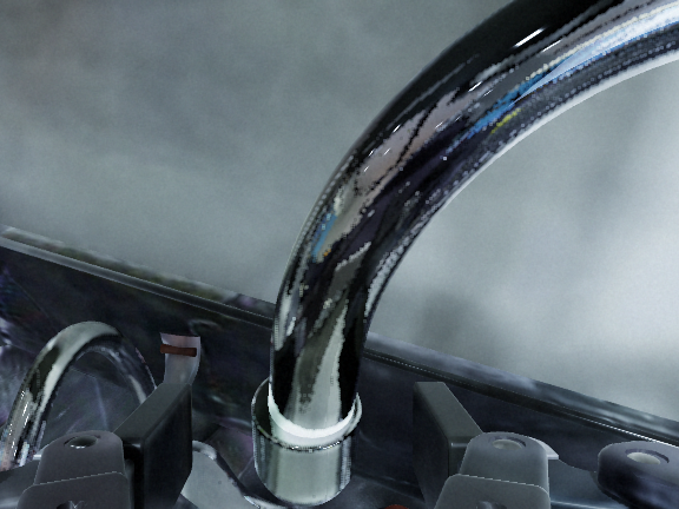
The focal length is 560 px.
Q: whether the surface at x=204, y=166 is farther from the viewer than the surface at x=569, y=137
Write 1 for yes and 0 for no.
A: 1
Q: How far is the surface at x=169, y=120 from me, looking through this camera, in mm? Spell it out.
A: two hundred seventy-five millimetres
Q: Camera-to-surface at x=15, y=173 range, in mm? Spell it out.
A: three hundred thirty-nine millimetres
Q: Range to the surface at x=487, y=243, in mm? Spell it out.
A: two hundred forty-six millimetres
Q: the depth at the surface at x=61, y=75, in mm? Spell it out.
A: two hundred eighty-six millimetres
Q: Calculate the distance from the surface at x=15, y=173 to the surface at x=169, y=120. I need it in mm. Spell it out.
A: one hundred thirty-four millimetres
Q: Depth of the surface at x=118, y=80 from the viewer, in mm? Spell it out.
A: two hundred seventy-four millimetres
